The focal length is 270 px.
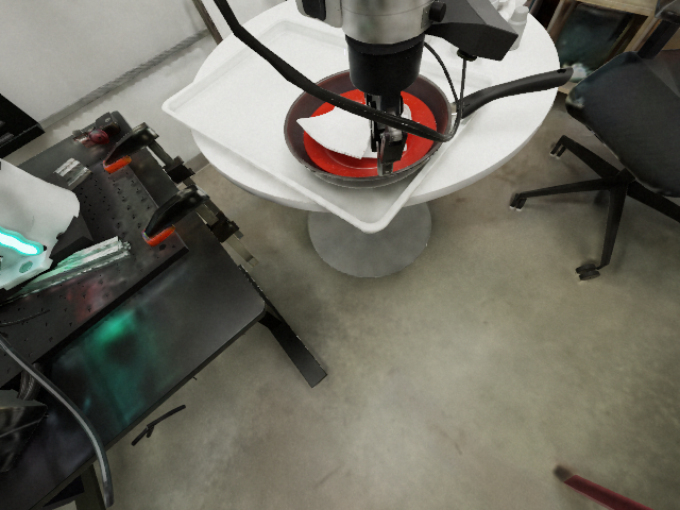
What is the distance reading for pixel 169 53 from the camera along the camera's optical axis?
1.18m

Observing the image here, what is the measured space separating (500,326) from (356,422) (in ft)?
2.12

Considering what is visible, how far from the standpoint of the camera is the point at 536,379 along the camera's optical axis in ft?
3.10

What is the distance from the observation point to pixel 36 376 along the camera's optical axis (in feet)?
0.88

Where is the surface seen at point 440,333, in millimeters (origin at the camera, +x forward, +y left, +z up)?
(1051, -389, -303)

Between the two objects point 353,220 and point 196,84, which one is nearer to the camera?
point 353,220

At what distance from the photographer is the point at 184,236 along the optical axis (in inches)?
16.12

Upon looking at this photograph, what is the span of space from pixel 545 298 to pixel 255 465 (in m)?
1.24

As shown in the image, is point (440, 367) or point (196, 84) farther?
point (440, 367)

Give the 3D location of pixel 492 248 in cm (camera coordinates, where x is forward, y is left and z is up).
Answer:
(117.9, -66.4, 3.0)

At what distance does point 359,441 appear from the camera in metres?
0.93

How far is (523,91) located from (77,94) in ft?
5.01

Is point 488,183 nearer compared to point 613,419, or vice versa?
point 613,419

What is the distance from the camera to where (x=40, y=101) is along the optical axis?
1.02 m

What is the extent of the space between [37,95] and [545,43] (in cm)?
164.3

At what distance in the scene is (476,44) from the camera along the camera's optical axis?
0.23 metres

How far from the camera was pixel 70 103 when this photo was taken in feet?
3.53

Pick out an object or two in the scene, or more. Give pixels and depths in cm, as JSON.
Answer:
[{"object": "office chair", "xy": [621, 96], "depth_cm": 82.2}, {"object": "cable", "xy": [64, 402], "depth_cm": 26.9}, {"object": "clamp", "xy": [107, 124], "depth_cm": 52.2}]
